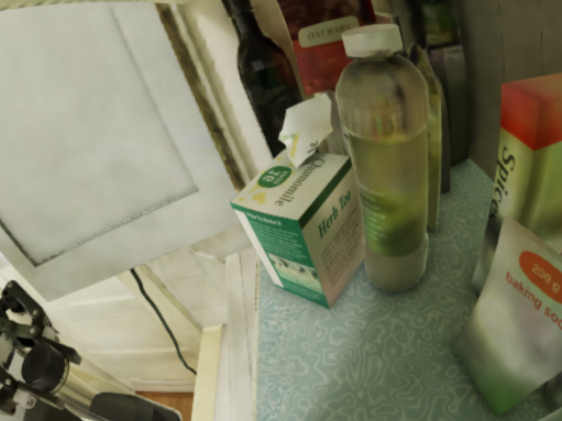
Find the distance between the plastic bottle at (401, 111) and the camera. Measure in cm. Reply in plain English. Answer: Roughly 14.3 centimeters from the viewpoint.
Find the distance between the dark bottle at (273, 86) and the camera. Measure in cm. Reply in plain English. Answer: Roughly 30.3 centimeters from the viewpoint.
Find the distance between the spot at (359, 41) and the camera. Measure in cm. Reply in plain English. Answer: Roughly 13.6 centimeters from the viewpoint.
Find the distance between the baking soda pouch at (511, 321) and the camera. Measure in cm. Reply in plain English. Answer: Roughly 11.2 centimeters from the viewpoint.
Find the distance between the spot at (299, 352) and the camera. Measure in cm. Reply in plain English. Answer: Roughly 22.8 centimeters from the viewpoint.
